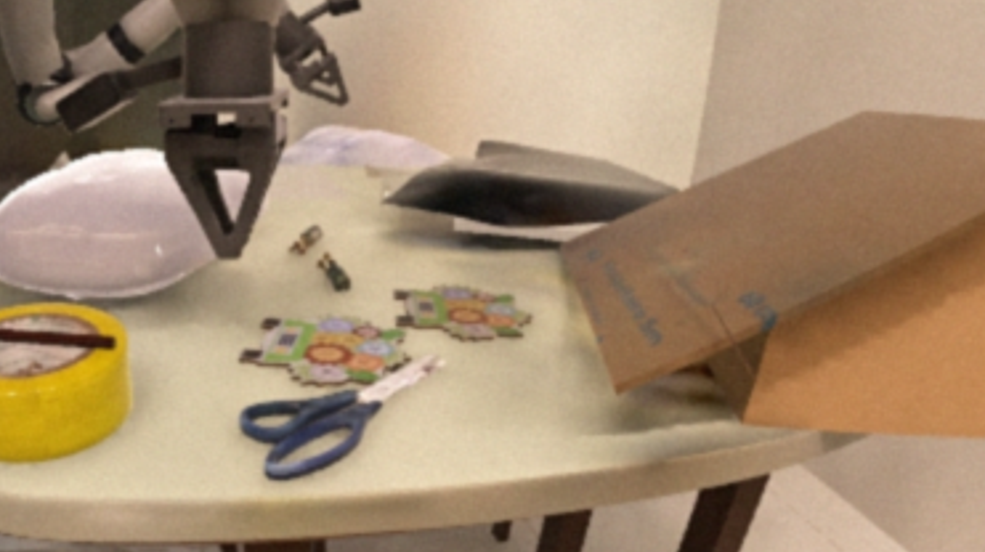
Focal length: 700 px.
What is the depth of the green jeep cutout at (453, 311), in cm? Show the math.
Actual size ≈ 9.8 cm
Endpoints: (404, 302), (522, 324)
Apparent size = √((522 − 404)² + (324 − 302)²) = 120 px
Depth = focal length × actual size ÷ apparent size = 700 × 9.8 ÷ 120 = 57.2 cm
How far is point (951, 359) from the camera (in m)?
0.417
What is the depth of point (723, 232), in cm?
54.1
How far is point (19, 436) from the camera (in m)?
0.307
